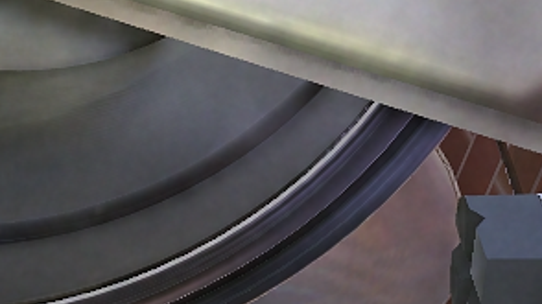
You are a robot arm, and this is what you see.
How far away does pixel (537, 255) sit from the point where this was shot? about 150 mm
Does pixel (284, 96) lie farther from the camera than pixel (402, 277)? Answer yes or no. no
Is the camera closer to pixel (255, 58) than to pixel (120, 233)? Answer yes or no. yes
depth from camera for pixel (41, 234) about 608 mm
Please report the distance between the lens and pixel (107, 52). about 855 mm
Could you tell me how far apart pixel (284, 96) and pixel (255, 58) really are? about 143 mm
